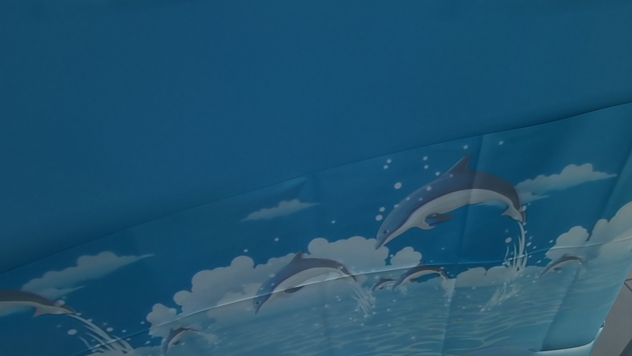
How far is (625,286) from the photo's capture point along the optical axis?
5.968 feet

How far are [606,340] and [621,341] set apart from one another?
52 millimetres

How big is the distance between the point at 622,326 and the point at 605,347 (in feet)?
0.436

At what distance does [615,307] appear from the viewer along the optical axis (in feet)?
5.737

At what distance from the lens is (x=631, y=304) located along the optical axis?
1.753 meters

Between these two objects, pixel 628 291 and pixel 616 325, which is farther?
pixel 628 291

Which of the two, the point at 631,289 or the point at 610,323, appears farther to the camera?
the point at 631,289

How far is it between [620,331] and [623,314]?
82 millimetres

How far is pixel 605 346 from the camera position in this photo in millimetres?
1629

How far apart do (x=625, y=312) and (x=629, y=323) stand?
46 millimetres

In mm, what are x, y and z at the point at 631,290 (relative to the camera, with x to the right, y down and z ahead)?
(1266, 452, 1801)

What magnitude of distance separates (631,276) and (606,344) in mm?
387

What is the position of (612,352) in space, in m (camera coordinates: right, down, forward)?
(1.061, 0.624, 1.610)

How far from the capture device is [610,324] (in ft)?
5.556

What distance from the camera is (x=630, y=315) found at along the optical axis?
171.7 cm

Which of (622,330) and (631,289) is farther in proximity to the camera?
(631,289)

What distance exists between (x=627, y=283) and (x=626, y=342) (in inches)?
11.65

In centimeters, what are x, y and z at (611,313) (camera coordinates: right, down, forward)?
(113.7, 52.1, 172.8)

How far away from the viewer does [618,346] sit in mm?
1626

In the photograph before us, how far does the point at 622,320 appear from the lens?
1.703m

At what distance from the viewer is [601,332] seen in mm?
1671
